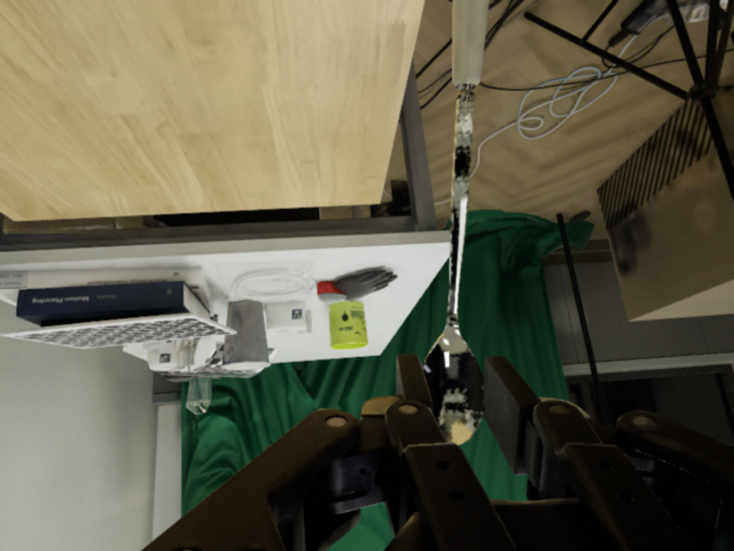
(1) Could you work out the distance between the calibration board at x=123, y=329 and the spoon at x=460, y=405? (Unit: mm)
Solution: about 744 mm
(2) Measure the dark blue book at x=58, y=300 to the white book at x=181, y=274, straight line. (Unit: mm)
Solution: about 178 mm
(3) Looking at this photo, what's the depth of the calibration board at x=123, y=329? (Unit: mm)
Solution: about 781 mm
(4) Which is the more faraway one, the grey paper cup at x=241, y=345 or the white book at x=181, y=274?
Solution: the grey paper cup
